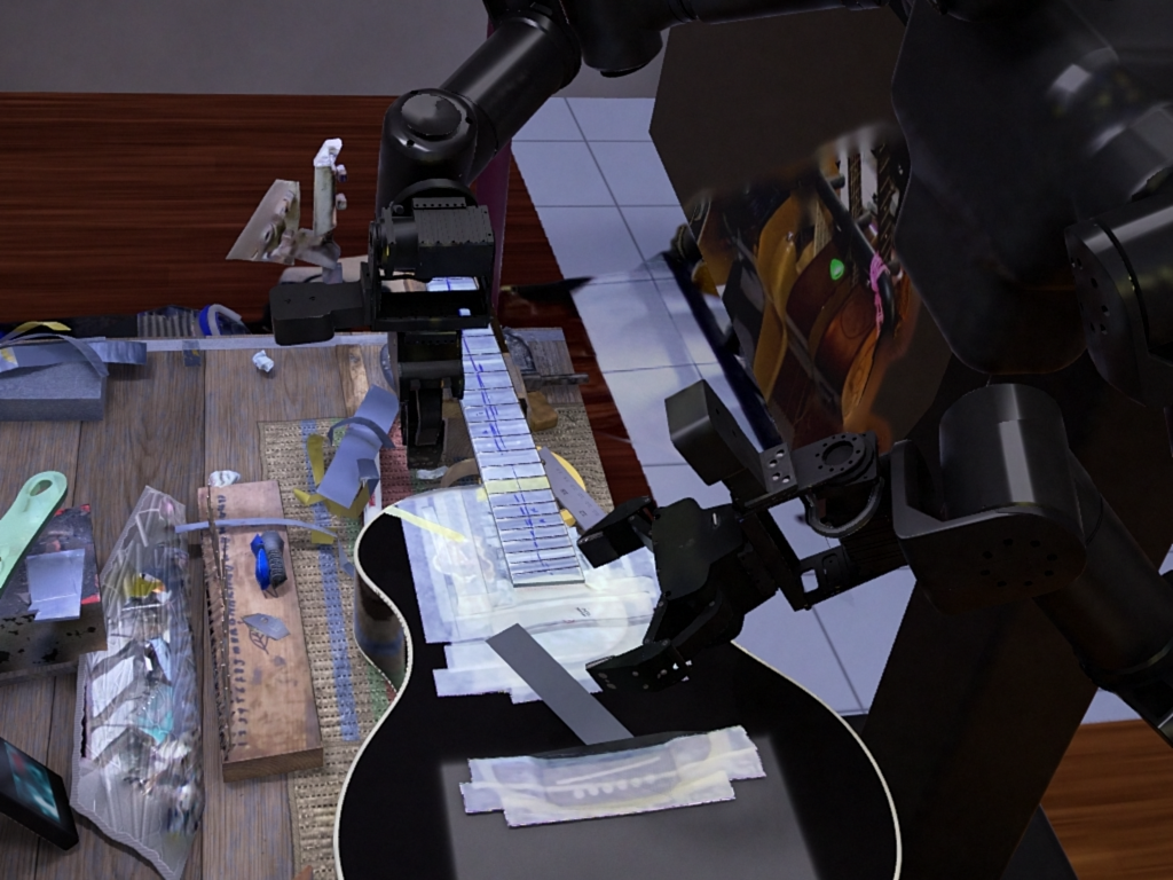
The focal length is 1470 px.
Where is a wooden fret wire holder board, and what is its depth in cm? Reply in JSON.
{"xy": [275, 713], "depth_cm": 111.0}
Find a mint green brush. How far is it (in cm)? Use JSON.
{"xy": [25, 529], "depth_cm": 114.9}
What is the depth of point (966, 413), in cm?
90.2
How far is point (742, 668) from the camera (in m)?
1.099
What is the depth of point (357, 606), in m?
1.161
